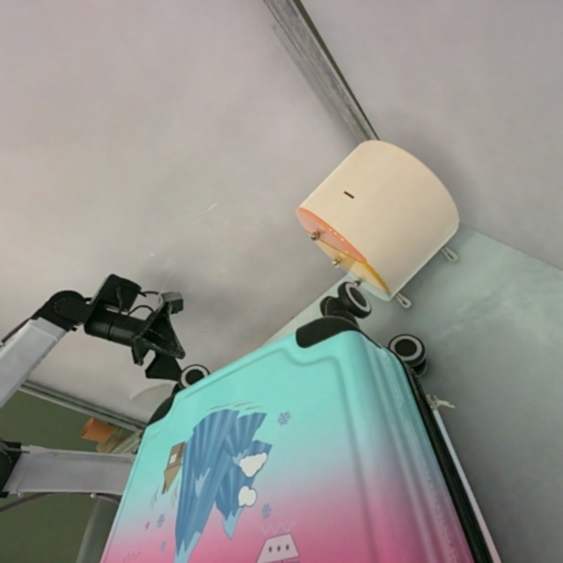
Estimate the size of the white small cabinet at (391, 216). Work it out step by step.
True size ≈ 22.6 cm
Edge pixels: (342, 268), (434, 173)
Size in the image = √((434 − 342)² + (268 − 173)²) = 132 px
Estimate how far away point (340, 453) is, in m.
0.226
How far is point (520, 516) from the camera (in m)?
0.306
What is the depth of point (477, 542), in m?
0.228
